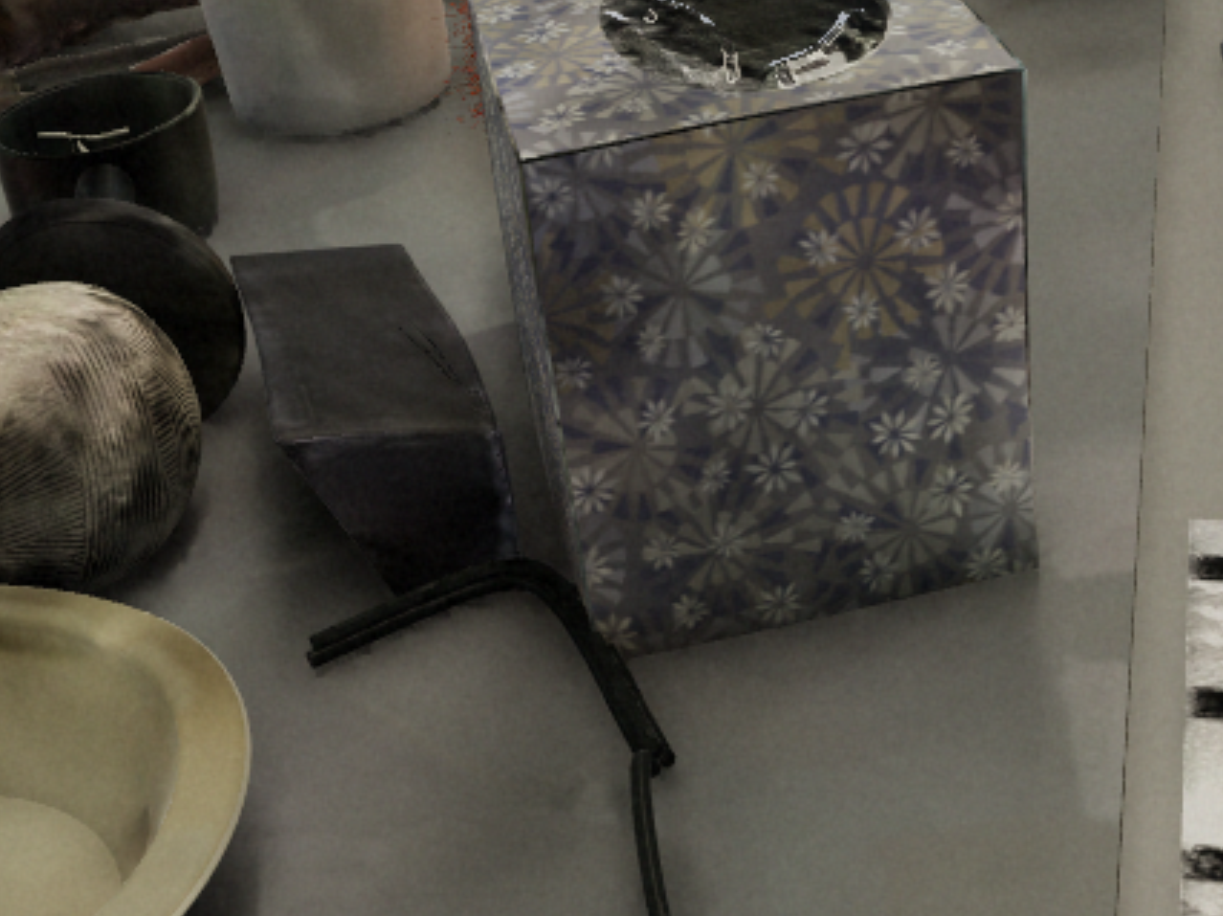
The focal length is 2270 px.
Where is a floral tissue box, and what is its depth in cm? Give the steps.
Position in the image: (836, 248)
Edges: (517, 324), (1027, 241)
Span in pixels = sqrt((1027 - 517)**2 + (324 - 241)**2) = 517 px
Physical span ~ 11.5 cm
Depth = focal length * physical span / span in pixels = 2270 * 11.5 / 517 = 50.5 cm
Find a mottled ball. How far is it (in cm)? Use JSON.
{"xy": [93, 423], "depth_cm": 55.2}
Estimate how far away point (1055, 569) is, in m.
0.530
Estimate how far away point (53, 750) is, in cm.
50.6
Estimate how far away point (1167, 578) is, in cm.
53.2
